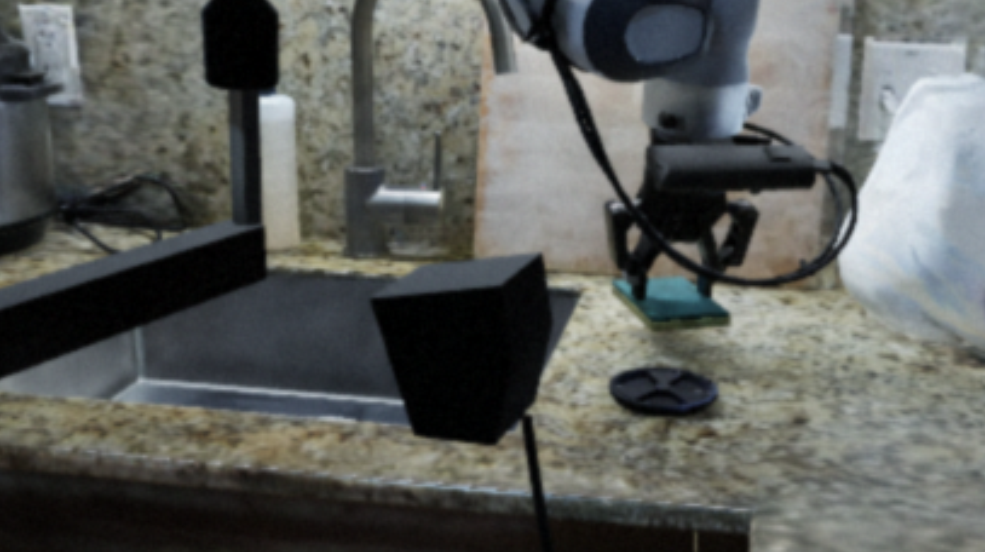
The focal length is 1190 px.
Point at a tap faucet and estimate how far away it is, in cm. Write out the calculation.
Pixel: (373, 202)
Edge pixels: (375, 167), (375, 259)
Apparent span = 259 - 167 = 92 px
True span ≈ 10.5 cm
Depth = focal length · true span / apparent span = 1190 · 10.5 / 92 = 135.8 cm
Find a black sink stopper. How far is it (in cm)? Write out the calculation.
Pixel: (644, 393)
Edge pixels: (609, 392), (718, 392)
Apparent span = 718 - 609 = 109 px
True span ≈ 8.9 cm
Depth = focal length · true span / apparent span = 1190 · 8.9 / 109 = 97.2 cm
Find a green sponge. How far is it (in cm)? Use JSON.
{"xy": [671, 296], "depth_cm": 110.3}
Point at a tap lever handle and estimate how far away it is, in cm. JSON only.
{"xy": [431, 199], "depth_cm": 134.1}
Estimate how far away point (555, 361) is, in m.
1.066
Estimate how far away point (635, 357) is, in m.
1.085
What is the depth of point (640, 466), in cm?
86.6
